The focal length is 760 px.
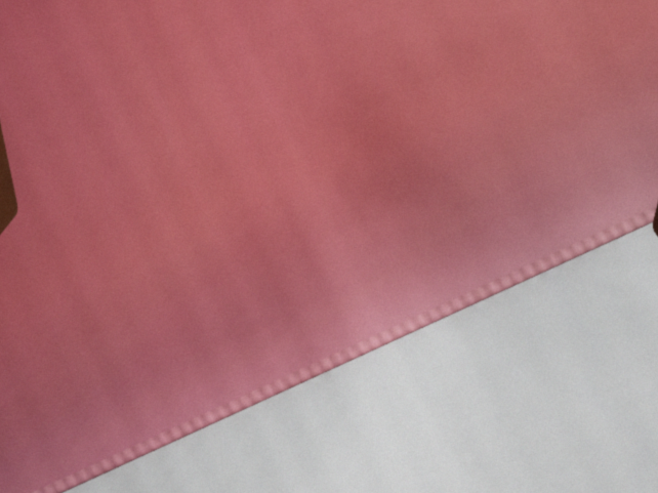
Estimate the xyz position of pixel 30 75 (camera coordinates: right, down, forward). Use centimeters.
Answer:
(-6.2, -3.6, 15.7)

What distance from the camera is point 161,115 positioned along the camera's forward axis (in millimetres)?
156

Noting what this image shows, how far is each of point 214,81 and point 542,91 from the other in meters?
0.07

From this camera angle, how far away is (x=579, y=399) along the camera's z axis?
0.503 feet

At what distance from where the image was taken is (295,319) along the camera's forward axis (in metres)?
0.15

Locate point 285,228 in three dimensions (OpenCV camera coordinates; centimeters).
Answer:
(-0.9, -0.4, 15.5)

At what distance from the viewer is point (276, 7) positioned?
0.15 metres

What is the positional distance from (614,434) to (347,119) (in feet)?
0.27

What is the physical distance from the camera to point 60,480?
0.16 meters

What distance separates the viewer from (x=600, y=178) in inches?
5.99

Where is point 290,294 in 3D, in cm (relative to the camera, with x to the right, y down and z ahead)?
(-0.8, 1.0, 15.4)

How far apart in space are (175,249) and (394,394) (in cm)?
5.3

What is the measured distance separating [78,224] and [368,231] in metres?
0.06

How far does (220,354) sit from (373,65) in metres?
0.07

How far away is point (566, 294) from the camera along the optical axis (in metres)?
0.15

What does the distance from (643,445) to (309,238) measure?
0.08m

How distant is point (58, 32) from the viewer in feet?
0.52

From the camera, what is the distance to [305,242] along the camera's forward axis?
15.4 centimetres
